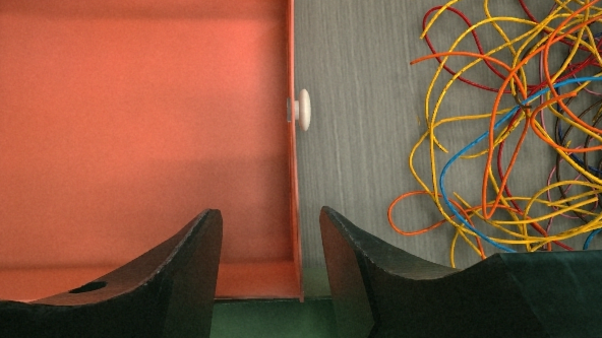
Query: Say whether the yellow cable @ x=578, y=229 is located less than 87 millimeters from the camera that shot this.
A. No
B. Yes
Result: A.
Query: From the camera, how far is point x=380, y=29?
A. 210 millimeters
B. 142 millimeters
Result: A.
Query: Point x=261, y=165 is how far from the camera?
A. 201 millimeters
B. 306 millimeters
Result: A.
Query: Tell me the distance from the viewpoint to the orange cable @ x=550, y=86.
A. 24 millimeters
B. 168 millimeters
C. 46 millimeters
D. 88 millimeters
Result: B.
Query: Given 100 millimeters, is the red cable @ x=590, y=62 nearer the camera than that?
A. No
B. Yes
Result: A.
